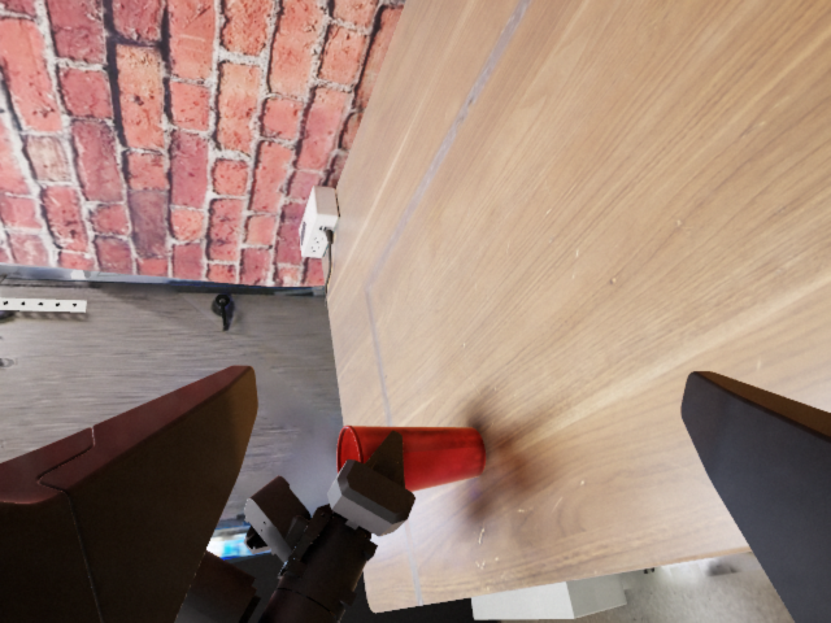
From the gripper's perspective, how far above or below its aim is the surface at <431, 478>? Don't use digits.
Twenty-eight centimetres down.
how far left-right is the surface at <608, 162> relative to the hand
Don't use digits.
Thirteen centimetres to the right.
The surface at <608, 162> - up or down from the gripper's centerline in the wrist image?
Up.
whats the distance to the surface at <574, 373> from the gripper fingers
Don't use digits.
Thirty-four centimetres.
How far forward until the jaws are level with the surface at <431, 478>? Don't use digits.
Thirty-three centimetres.
